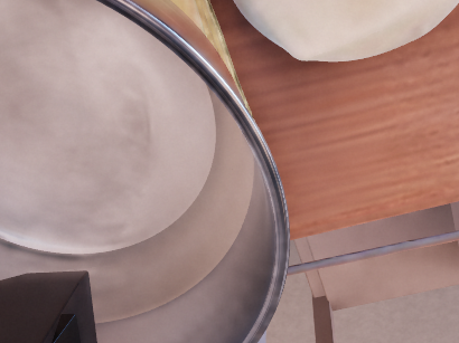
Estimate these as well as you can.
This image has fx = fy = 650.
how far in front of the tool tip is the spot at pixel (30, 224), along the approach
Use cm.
Around 9.6 cm
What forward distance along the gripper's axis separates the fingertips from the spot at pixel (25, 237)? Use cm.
Around 9.6 cm
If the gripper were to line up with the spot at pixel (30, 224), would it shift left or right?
Left
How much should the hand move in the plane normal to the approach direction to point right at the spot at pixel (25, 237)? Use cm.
Left: 7.4 cm, down: 4.4 cm
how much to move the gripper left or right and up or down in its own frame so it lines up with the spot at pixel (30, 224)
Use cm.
Left: 7.1 cm, down: 4.0 cm
